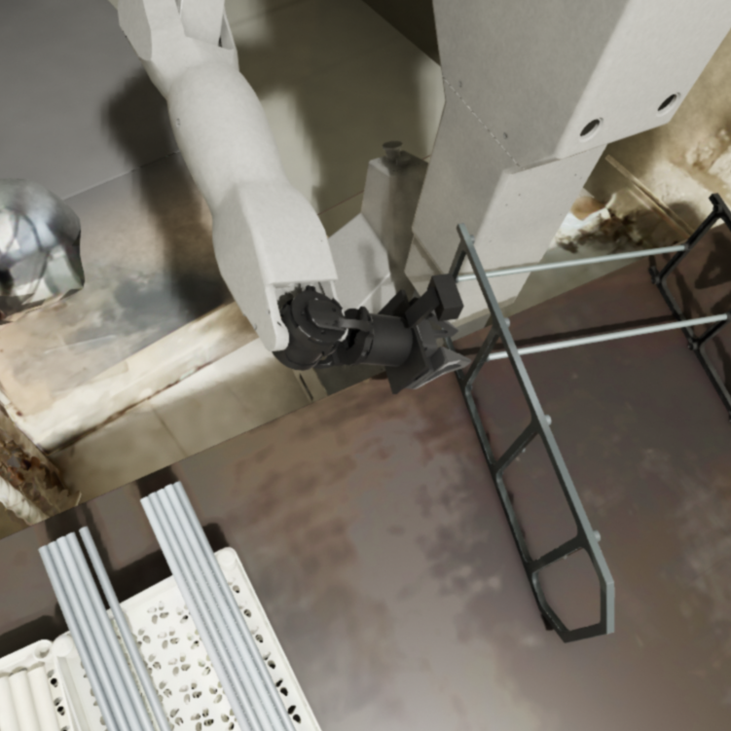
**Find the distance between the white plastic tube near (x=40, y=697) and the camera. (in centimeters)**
58.6 cm

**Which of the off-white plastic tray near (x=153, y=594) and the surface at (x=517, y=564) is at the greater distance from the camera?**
The surface at (x=517, y=564)

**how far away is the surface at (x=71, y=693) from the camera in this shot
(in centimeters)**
55.6 cm

